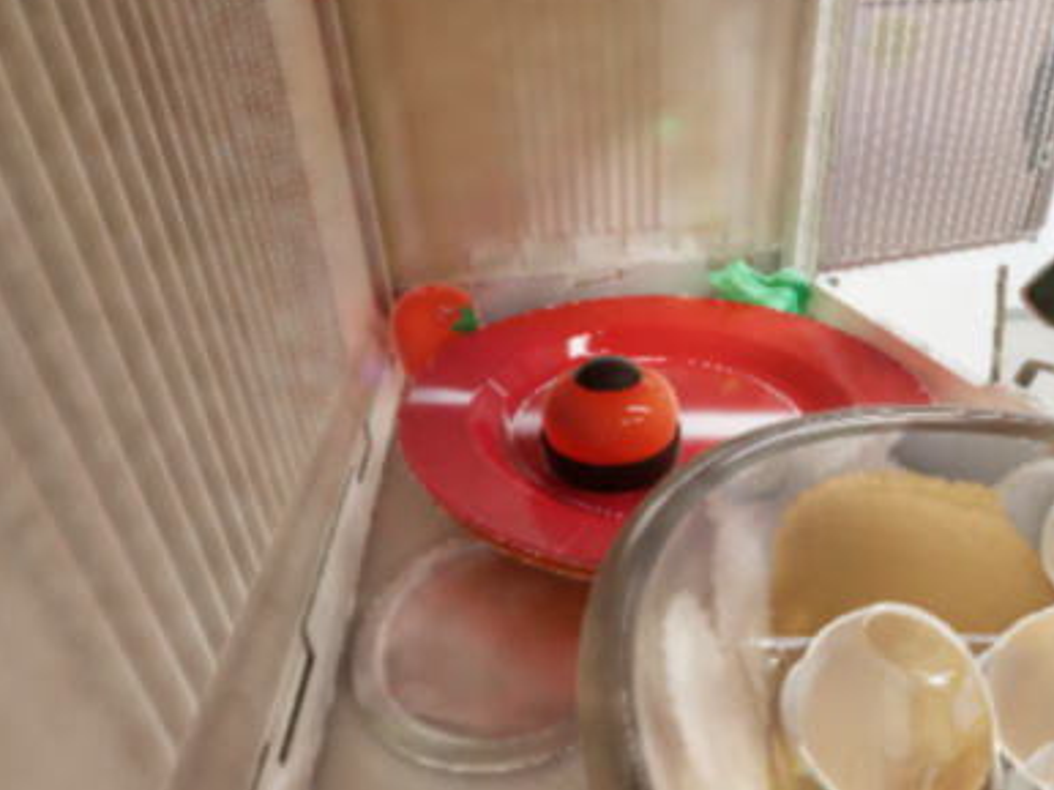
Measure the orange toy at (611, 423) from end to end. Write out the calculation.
Real size ≈ 6.0 cm
Endpoints: (611, 356), (611, 494)
Size in the image = 494 - 356 = 138 px
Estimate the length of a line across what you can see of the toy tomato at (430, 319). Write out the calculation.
Real size ≈ 5.4 cm
Endpoints: (396, 347), (466, 292)
Size in the image = sqrt((466 - 396)^2 + (347 - 292)^2) = 89 px
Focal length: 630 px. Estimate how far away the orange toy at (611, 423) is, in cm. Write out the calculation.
Distance from the camera = focal length * real size / size in the image = 630 * 6.0 / 138 = 27.4 cm
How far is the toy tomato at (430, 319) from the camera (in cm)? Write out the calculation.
Distance from the camera = focal length * real size / size in the image = 630 * 5.4 / 89 = 38.2 cm
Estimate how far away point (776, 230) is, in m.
0.445
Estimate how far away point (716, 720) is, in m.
0.163
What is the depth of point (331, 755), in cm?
18.9
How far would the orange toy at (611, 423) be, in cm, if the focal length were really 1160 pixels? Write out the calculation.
Distance from the camera = focal length * real size / size in the image = 1160 * 6.0 / 138 = 50.4 cm
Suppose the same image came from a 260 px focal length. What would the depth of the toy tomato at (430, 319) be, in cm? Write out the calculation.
Distance from the camera = focal length * real size / size in the image = 260 * 5.4 / 89 = 15.8 cm
